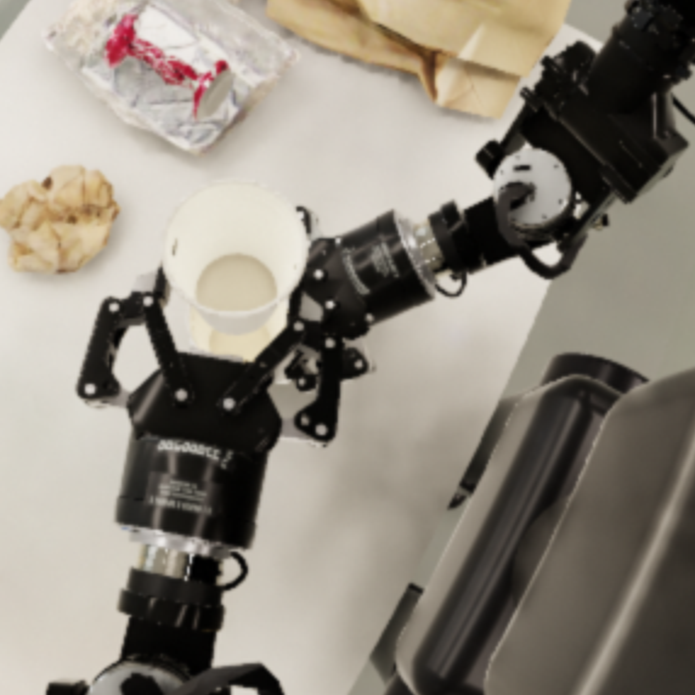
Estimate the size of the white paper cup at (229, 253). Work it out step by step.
Physical size ≈ 8.0 cm
Edge pixels: (184, 299), (286, 198)
Size in pixels = √((286 − 184)² + (299 − 198)²) = 144 px
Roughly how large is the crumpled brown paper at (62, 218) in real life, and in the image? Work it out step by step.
Physical size ≈ 10.8 cm
Edge pixels: (7, 248), (113, 192)
Size in pixels = √((113 − 7)² + (248 − 192)²) = 120 px
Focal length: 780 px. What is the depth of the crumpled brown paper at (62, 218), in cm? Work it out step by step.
Distance = focal length × physical size / size in pixels = 780 × 10.8 / 120 = 70.2 cm
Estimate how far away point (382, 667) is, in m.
0.665
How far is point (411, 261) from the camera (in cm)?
54.2
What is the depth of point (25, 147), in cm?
72.4
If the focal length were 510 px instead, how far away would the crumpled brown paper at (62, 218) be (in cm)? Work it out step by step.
Distance = focal length × physical size / size in pixels = 510 × 10.8 / 120 = 45.9 cm
